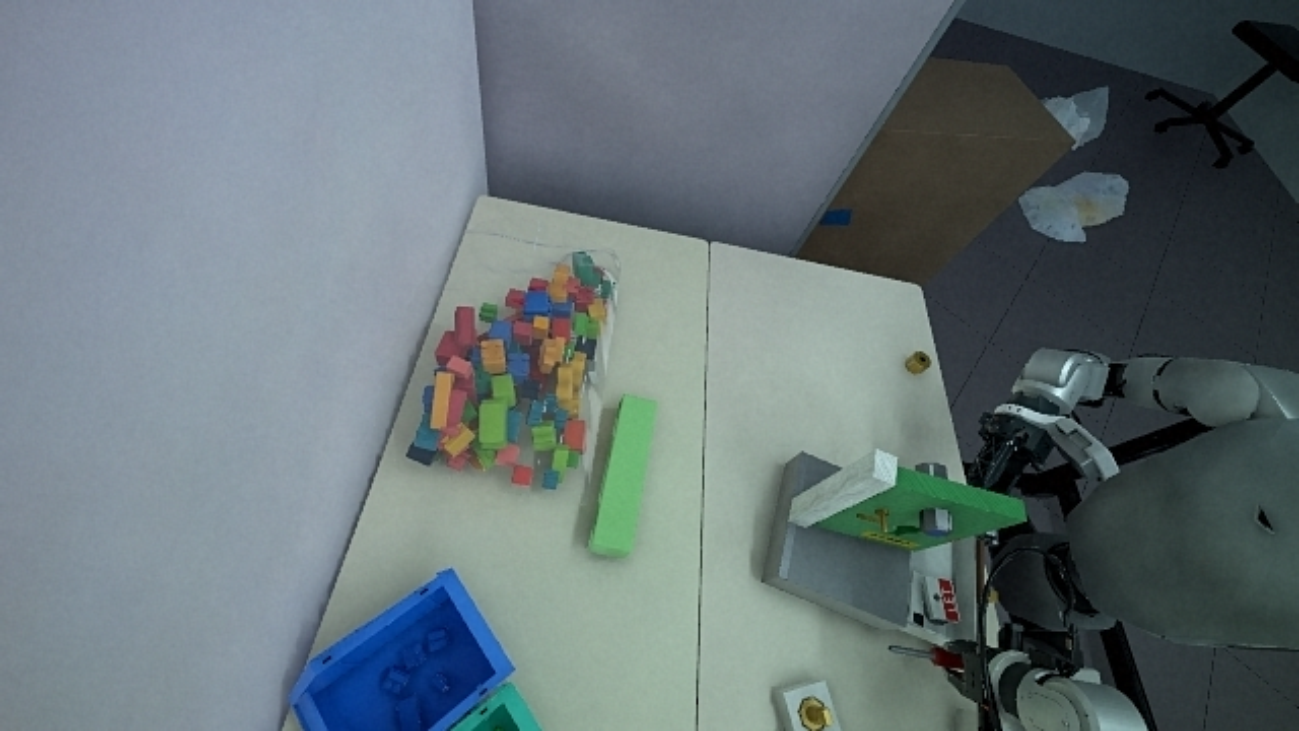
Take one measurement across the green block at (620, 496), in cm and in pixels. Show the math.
Physical size ≈ 18.7 cm
Endpoints: (608, 556), (640, 398)
Size in pixels = √((640 − 608)² + (556 − 398)²) = 161 px
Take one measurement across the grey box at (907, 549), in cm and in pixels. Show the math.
Physical size ≈ 26.2 cm
Endpoints: (777, 504), (983, 576)
Size in pixels = √((983 − 777)² + (576 − 504)²) = 218 px
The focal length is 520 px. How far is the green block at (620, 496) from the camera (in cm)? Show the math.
Depth = focal length × physical size / size in pixels = 520 × 18.7 / 161 = 60.4 cm
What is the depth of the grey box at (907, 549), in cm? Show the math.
Depth = focal length × physical size / size in pixels = 520 × 26.2 / 218 = 62.5 cm
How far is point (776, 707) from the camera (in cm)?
55.2
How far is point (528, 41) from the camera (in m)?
0.68
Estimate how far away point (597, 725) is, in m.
0.51
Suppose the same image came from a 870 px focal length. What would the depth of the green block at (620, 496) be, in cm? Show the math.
Depth = focal length × physical size / size in pixels = 870 × 18.7 / 161 = 101.0 cm
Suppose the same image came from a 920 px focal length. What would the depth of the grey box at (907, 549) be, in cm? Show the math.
Depth = focal length × physical size / size in pixels = 920 × 26.2 / 218 = 110.6 cm
